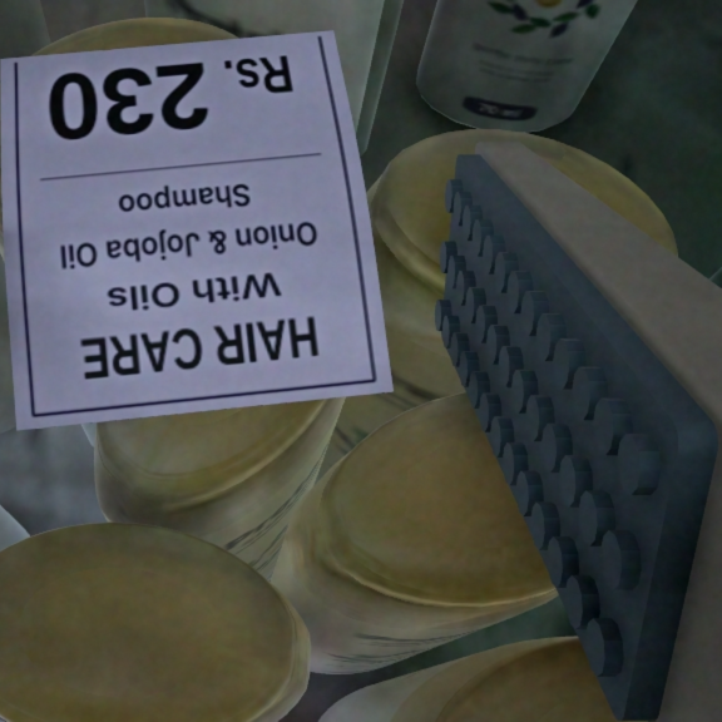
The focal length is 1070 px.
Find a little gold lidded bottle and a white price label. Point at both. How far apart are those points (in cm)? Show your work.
Little gold lidded bottle: at (102, 33), depth ≈ 13.2 cm
White price label: at (238, 183), depth ≈ 12.1 cm
Difference across the image ≈ 2.6 cm
Depth difference = 13.2 − 12.1 = 1.1 cm
Distance = √(difference across the image² + depth difference²) = √(2.6² + 1.1²) = 2.8 cm
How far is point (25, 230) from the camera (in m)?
0.119
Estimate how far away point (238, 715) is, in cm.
10.6
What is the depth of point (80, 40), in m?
0.131
